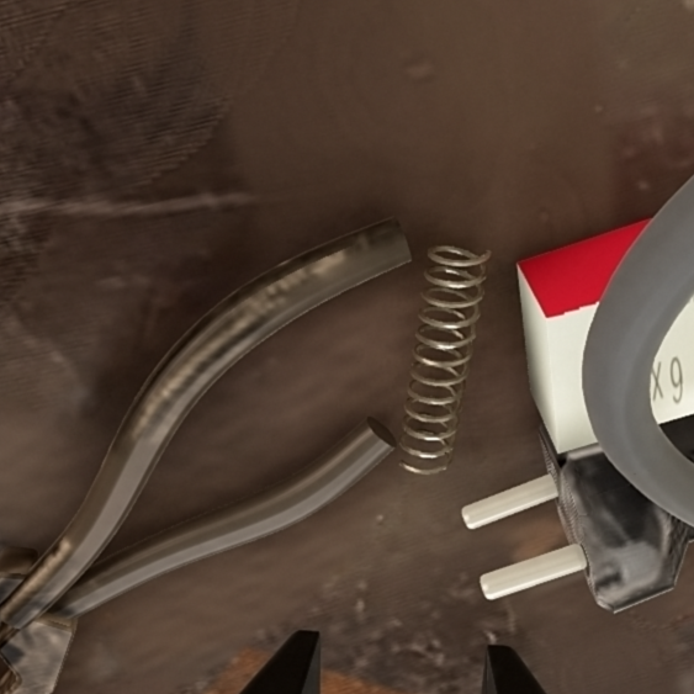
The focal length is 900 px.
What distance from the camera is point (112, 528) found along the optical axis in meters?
0.17

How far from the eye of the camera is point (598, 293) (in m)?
0.15

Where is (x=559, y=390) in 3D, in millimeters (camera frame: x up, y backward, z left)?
(-7, -154, -36)

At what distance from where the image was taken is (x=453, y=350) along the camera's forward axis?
0.17 metres

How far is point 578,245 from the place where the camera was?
0.16 m

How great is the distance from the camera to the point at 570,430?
0.520ft

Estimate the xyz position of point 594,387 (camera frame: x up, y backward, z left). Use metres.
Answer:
(-0.005, -0.112, -0.031)

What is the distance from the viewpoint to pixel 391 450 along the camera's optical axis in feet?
0.57

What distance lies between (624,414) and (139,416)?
8.3 cm

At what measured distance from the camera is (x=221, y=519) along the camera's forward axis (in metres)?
0.18

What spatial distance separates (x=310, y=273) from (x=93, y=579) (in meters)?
0.08

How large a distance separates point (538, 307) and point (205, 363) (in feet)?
0.19

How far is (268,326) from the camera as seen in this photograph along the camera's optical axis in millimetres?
151
